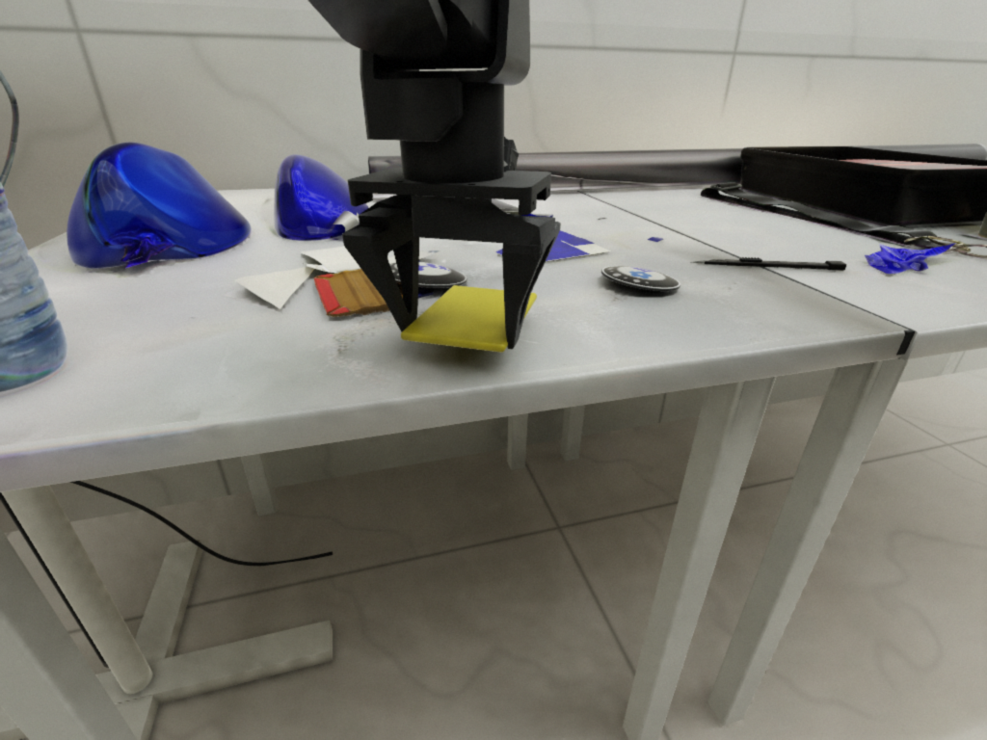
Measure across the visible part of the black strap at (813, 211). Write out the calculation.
Real span: about 37.2 cm
Opposite edges: (710, 187), (970, 249)
Span in pixels = sqrt((970 - 710)^2 + (249 - 187)^2) = 267 px
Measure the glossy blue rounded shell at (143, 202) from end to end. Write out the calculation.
Real span: about 15.8 cm
Opposite edges: (69, 212), (218, 192)
Span in pixels = sqrt((218 - 69)^2 + (212 - 192)^2) = 150 px
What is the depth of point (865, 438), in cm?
52.6
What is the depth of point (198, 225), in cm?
53.8
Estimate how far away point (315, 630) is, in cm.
89.1
